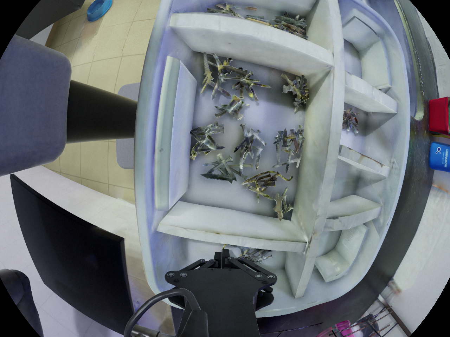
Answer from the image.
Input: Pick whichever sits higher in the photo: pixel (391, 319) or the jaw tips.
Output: The jaw tips are higher in the photo.
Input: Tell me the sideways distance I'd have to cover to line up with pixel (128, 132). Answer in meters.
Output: From here, 0.27 meters to the left.
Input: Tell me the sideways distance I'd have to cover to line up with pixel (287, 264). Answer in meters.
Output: From here, 0.09 meters to the right.
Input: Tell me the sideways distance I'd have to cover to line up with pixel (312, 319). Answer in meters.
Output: From here, 0.21 meters to the right.
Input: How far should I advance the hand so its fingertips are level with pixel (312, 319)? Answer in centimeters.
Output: Still 7 centimeters.
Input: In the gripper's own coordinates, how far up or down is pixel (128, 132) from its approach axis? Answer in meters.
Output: The gripper should go 0.21 meters up.
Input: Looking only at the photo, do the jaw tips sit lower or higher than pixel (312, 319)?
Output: The jaw tips are higher in the photo.
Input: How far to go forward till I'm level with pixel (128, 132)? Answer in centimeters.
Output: Still 24 centimeters.
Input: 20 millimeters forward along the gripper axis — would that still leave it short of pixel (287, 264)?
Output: nope
